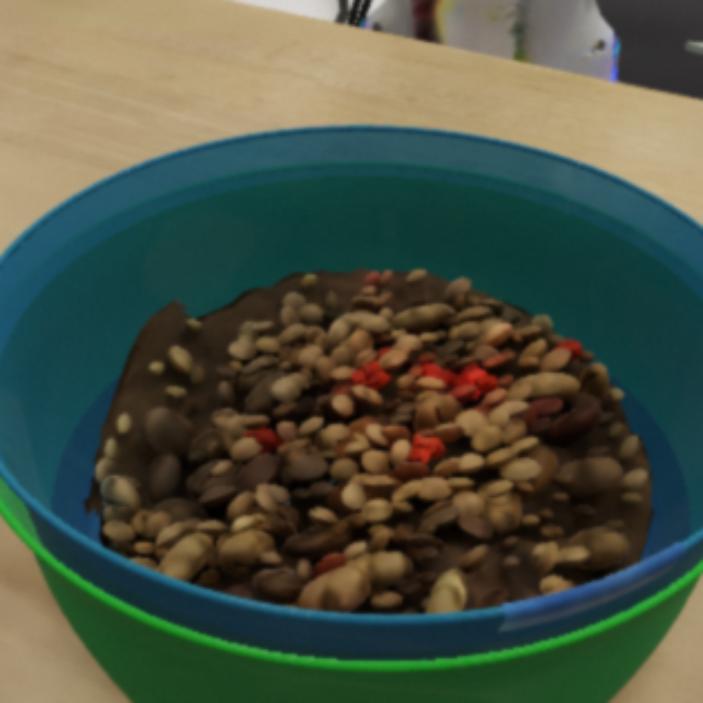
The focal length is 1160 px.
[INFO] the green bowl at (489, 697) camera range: 0.140 meters
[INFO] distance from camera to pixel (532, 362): 0.202 meters
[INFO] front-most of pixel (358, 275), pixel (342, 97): Pixel (358, 275)
